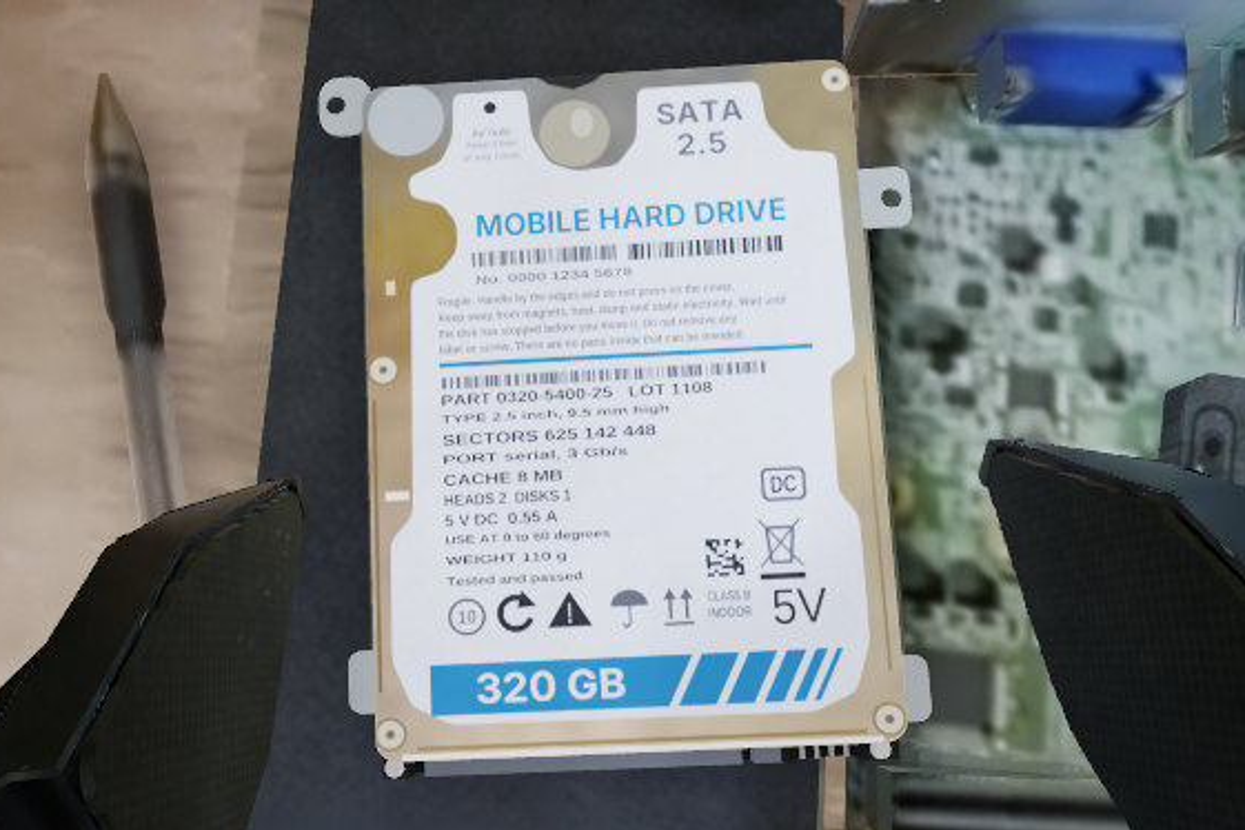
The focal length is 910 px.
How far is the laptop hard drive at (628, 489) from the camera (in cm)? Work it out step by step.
Actual size ≈ 9.7 cm
Opposite edges: (612, 73), (640, 767)
Apparent size = sqrt((640 - 612)^2 + (767 - 73)^2) = 695 px
Depth = focal length * actual size / apparent size = 910 * 9.7 / 695 = 12.7 cm
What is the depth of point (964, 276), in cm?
16.0
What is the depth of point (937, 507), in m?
0.155
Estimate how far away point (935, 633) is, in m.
0.152
